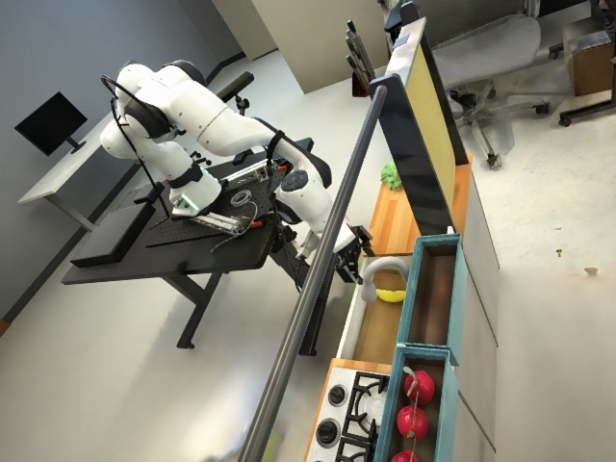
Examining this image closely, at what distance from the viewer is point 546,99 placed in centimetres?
201.4

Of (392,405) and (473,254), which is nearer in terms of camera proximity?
(392,405)

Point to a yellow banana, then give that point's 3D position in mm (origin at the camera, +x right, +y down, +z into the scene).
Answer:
(387,296), at (227, 189, 1064)

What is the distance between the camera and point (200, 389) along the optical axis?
186.4 centimetres

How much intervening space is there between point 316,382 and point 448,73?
155.0 centimetres

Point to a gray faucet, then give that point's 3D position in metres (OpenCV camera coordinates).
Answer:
[370,289], at (0.138, 0.129, 0.825)

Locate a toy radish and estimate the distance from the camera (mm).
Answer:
(415,433), 595 mm

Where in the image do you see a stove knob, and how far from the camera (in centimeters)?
(324,432), 79.9 centimeters

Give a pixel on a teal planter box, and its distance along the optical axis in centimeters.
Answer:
[428,318], 77.3 centimeters

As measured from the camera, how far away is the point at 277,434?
4.939 feet

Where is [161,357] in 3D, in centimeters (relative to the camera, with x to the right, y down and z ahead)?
(-85.8, 74.0, 217.3)

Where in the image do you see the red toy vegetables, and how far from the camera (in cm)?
[423, 385], 63.2 cm

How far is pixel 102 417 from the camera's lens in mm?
2083

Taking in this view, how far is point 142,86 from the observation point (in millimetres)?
897

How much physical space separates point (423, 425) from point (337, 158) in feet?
7.30

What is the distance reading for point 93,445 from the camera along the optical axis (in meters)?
1.97

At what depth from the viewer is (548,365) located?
1.21m

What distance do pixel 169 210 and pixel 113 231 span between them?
28.2 centimetres

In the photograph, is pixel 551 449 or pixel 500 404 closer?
pixel 551 449

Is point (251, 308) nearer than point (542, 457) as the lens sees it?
No

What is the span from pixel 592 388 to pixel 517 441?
274 mm

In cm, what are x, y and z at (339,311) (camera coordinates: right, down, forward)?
(14.8, 38.1, 176.0)

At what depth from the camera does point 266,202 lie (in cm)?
124.8
